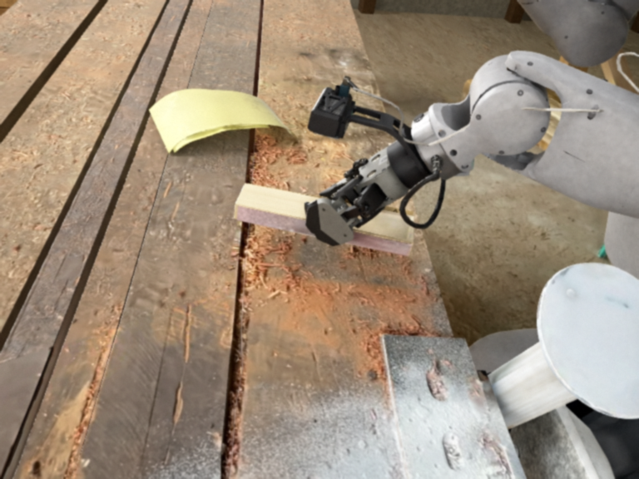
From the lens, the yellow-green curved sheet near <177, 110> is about 97.8 centimetres away.
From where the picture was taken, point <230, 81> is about 116.0 centimetres away.
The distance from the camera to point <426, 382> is 62.5 centimetres.
